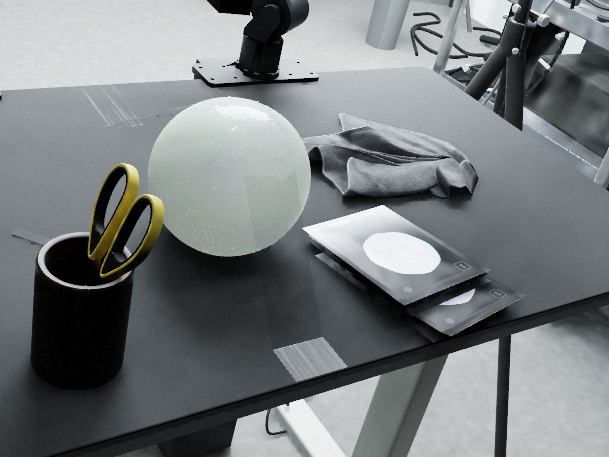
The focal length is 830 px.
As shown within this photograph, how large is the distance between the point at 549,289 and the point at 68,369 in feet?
1.842

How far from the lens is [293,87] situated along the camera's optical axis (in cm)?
129.1

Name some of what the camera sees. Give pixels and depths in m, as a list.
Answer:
- packet [374,243]: 0.924 m
- cup [79,340]: 0.655 m
- yellow scissors [121,232]: 0.646 m
- white balloon [183,175]: 0.789 m
- grey cloth [350,158]: 1.083 m

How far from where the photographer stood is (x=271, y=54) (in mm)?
1257

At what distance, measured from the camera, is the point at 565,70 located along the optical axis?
233.3 centimetres

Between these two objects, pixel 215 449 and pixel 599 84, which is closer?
pixel 215 449

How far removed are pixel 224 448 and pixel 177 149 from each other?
3.517ft

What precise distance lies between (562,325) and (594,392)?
0.259 meters

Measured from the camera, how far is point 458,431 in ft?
6.302

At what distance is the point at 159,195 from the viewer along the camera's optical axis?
2.683 ft

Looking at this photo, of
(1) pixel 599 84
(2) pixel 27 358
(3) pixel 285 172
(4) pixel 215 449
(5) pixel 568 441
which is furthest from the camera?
(1) pixel 599 84

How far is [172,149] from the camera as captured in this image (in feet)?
2.631

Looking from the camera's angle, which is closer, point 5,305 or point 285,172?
point 5,305

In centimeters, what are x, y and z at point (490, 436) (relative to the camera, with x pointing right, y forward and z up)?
(42.7, 193.0, -47.7)

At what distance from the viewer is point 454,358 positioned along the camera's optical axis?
84.01 inches

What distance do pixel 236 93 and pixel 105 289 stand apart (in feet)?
2.118

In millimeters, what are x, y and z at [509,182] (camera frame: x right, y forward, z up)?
(289, 1176, 65)

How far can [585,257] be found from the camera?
1.047 m
